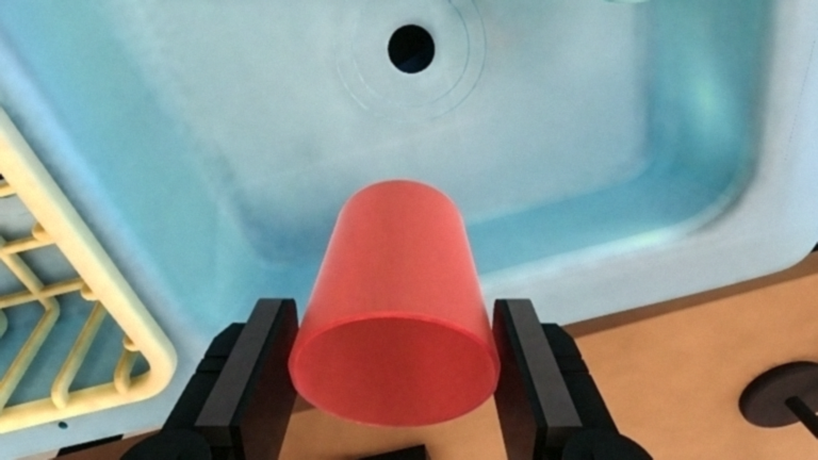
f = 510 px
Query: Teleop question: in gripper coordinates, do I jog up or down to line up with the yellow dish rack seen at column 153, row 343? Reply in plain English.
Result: Move the gripper down.
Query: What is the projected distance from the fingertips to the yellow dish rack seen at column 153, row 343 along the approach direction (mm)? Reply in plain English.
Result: Roughly 61 millimetres.
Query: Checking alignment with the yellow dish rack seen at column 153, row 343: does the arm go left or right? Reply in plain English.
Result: My answer: left.
